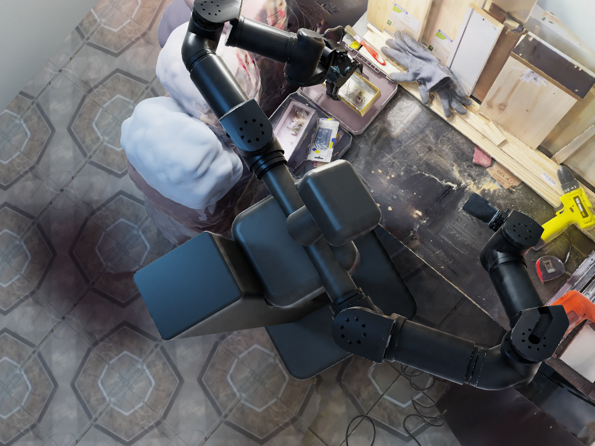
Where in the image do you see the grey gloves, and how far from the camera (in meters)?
(430,74), 1.690 meters

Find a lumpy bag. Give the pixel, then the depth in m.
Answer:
[172, 148], 1.642 m

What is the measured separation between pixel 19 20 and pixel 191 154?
1.628 m

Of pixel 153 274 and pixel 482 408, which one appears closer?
pixel 153 274

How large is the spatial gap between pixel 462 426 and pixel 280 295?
112.9 centimetres

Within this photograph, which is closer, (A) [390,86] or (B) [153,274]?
(B) [153,274]

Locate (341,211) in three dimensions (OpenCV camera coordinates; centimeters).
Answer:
(8.0, -2.1, 109.8)

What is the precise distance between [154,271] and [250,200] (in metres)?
0.989

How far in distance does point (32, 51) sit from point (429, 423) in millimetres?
2474

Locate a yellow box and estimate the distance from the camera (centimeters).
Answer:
(364, 112), 173.0 centimeters

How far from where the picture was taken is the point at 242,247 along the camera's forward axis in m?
1.292

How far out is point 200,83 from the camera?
1333mm

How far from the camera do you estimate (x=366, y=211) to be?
3.666ft

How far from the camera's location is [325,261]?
124.1 centimetres

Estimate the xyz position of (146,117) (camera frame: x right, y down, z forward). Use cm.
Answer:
(-41.9, -29.3, 168.1)

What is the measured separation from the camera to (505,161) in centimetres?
168.9

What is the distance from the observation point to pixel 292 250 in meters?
1.268

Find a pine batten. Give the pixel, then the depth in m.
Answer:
(540, 186), 1.663 m

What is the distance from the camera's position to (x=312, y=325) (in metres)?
2.349

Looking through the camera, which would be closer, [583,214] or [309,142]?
[583,214]

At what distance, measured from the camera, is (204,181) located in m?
1.654

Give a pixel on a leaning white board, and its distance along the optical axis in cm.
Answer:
[468,46], 157.4 cm
